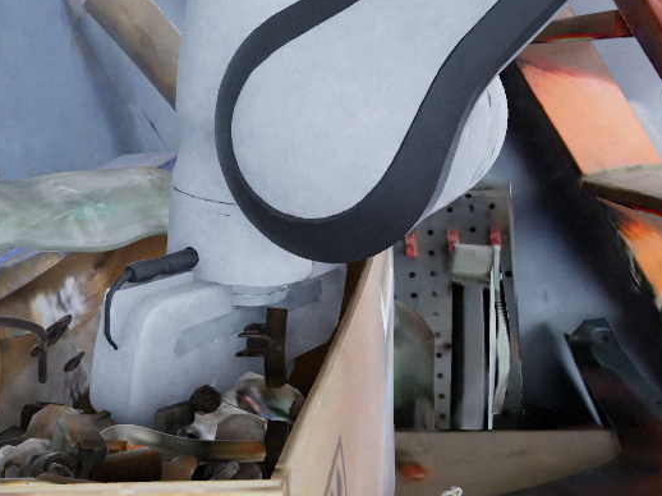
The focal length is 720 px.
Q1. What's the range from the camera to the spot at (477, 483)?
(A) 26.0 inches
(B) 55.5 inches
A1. (A)

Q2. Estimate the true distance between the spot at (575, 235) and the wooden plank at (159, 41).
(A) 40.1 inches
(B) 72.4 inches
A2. (A)

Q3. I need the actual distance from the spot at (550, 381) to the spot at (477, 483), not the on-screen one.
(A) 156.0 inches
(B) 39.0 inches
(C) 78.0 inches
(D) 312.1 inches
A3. (B)

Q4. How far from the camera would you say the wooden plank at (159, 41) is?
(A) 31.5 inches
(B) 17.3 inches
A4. (A)

